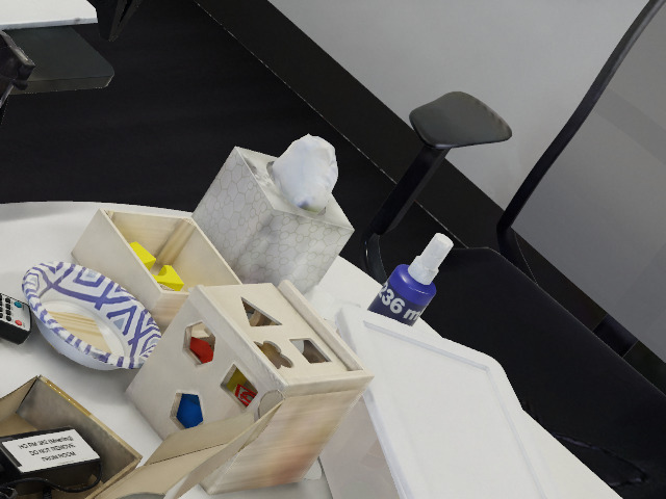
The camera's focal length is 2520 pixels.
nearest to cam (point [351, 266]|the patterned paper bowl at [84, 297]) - The patterned paper bowl at [84, 297]
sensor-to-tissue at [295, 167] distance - 2.6 metres
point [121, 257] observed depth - 2.5 metres
